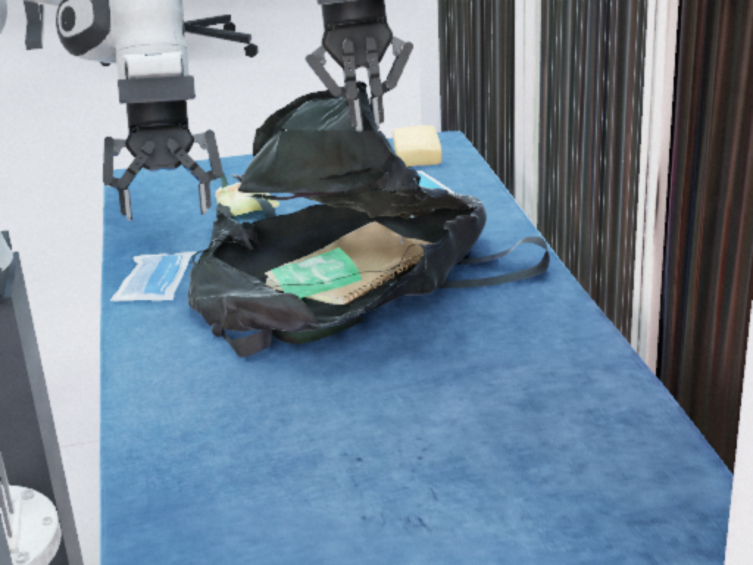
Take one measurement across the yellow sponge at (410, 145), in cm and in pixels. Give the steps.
Physical span ≈ 7.0 cm
Opposite edges: (394, 147), (439, 144)
Apparent span = √((439 − 394)² + (147 − 144)²) = 45 px
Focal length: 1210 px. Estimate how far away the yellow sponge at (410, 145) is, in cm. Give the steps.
Distance from the camera = focal length × physical span ÷ apparent span = 1210 × 7.0 ÷ 45 = 188.2 cm
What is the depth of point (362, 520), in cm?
112.3
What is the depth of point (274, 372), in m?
1.362
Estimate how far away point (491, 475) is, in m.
1.173
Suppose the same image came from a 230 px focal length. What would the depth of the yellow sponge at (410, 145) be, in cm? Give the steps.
Distance from the camera = focal length × physical span ÷ apparent span = 230 × 7.0 ÷ 45 = 35.8 cm
